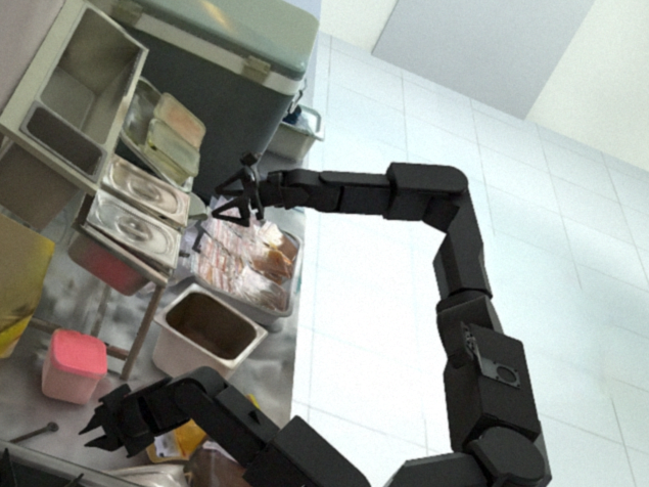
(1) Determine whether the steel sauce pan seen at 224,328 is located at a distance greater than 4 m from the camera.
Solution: no
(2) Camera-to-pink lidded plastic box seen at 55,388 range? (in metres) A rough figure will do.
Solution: about 2.0 m
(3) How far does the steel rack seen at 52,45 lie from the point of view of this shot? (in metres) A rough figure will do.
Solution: about 2.2 m
